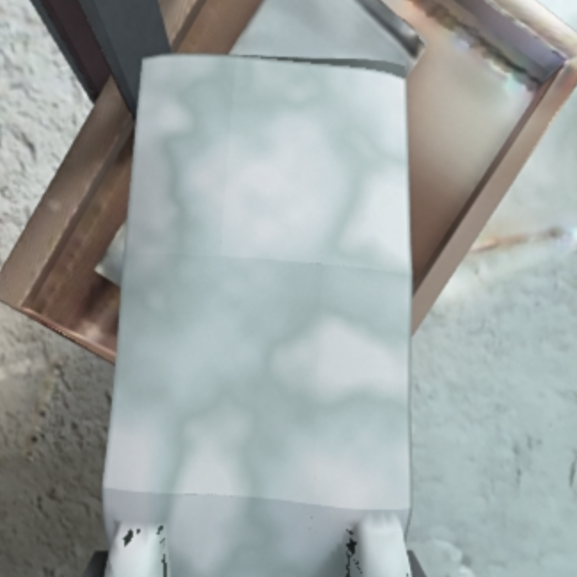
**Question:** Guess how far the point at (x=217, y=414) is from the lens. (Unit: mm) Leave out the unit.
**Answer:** 64

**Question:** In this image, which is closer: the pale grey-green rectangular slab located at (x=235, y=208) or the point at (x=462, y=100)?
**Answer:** pale grey-green rectangular slab located at (x=235, y=208)

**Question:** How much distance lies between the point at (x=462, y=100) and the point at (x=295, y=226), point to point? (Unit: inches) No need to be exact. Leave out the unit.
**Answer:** 5

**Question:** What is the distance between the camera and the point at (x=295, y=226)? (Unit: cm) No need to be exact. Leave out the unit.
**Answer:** 8

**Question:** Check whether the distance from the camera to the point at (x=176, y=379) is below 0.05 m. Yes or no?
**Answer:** No.

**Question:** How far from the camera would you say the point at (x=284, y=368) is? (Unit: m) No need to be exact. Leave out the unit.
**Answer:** 0.07

